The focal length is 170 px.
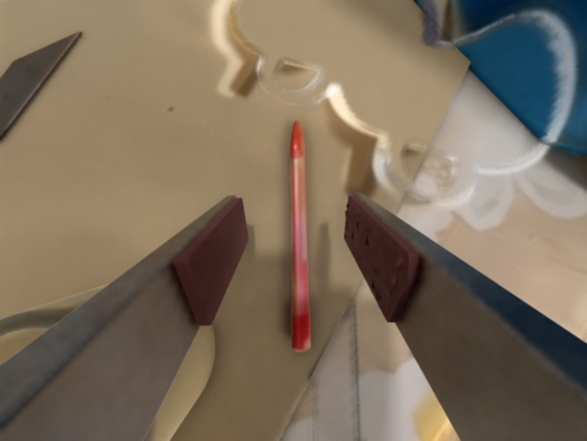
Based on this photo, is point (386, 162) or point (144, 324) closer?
point (144, 324)

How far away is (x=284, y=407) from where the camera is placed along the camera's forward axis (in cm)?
11.1

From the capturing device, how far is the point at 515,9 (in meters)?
0.11

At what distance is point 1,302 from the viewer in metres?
0.12

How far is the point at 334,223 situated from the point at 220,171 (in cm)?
8.9

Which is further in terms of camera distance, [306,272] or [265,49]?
[265,49]

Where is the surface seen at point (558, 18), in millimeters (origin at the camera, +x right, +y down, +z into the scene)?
(160, -122, 105)

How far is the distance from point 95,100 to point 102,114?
1.3 cm

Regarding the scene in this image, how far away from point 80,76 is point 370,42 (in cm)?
22.3

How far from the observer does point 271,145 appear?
4.98 inches

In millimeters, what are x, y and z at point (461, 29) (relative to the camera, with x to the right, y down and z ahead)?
(123, -140, 128)

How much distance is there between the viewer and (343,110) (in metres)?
0.13

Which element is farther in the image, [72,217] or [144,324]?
[72,217]

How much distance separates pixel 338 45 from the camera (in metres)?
0.13

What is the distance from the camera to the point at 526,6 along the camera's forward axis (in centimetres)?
10.9

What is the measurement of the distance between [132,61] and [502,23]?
26.4 cm

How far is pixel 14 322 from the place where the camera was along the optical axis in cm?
6.8
